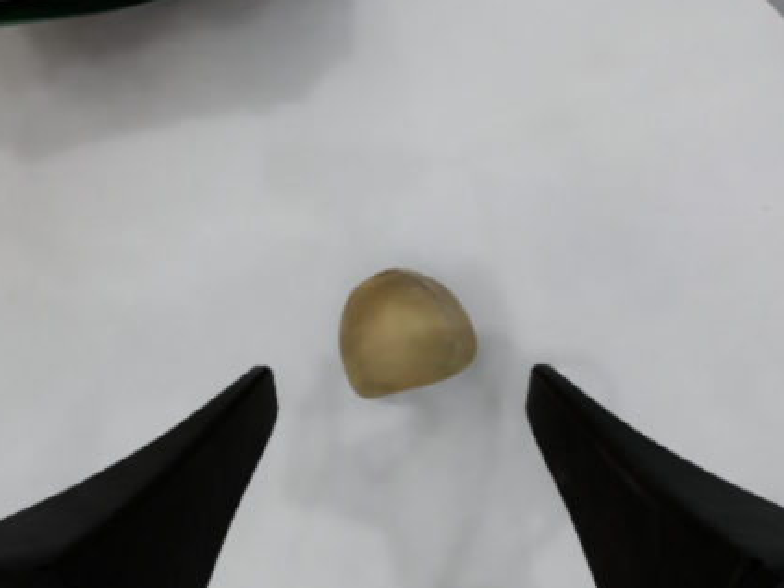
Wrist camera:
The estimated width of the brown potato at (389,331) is 2.1 in.
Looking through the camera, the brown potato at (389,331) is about 4.6 in away.
